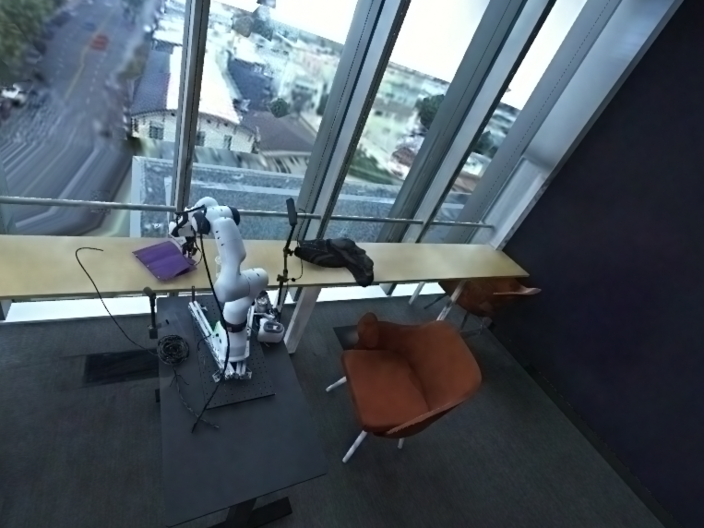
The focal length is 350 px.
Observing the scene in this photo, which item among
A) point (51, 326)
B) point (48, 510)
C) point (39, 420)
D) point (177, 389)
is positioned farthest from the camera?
point (51, 326)

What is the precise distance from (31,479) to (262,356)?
123.0cm

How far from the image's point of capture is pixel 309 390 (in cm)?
254.4

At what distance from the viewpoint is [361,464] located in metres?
2.289

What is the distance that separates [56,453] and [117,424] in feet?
0.919

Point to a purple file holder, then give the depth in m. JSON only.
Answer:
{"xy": [173, 264], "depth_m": 1.960}

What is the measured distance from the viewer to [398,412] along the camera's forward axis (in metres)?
2.142

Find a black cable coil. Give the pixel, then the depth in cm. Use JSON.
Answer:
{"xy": [182, 354], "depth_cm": 154.9}

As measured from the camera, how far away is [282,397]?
162.1 centimetres

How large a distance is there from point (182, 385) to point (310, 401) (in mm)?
1169

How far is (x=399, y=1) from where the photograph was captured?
1845 mm

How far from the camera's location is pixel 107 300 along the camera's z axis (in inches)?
95.67

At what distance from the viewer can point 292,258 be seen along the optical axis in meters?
2.416

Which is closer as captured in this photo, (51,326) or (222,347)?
(222,347)

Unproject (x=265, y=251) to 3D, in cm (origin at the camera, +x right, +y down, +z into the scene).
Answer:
(-61.0, -8.7, 236.9)

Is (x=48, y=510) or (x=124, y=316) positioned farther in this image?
(x=124, y=316)

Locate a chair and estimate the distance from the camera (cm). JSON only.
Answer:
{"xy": [432, 378], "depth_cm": 231.6}

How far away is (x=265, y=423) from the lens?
4.933ft

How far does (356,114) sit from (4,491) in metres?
2.668

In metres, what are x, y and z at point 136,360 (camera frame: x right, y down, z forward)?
(-1.419, 0.628, 2.211)
